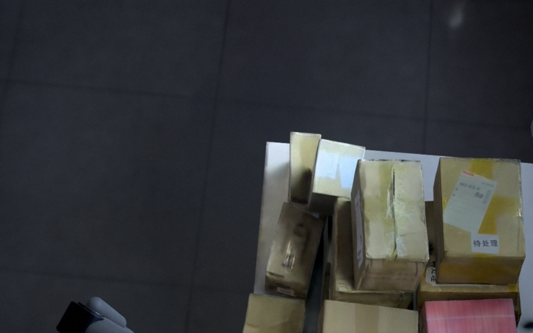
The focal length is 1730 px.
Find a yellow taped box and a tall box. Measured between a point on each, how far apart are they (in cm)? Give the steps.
Yellow taped box: pixel (486, 217), depth ≈ 342.7 cm
Tall box: pixel (382, 261), depth ≈ 341.0 cm
Offset in the image plane ≈ 22.4 cm
Depth offset = 342.7 - 341.0 = 1.7 cm
Total distance = √(offset in the image plane² + depth offset²) = √(22.4² + 1.7²) = 22.5 cm
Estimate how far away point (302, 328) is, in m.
3.714
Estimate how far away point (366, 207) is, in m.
3.447
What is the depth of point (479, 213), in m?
3.430
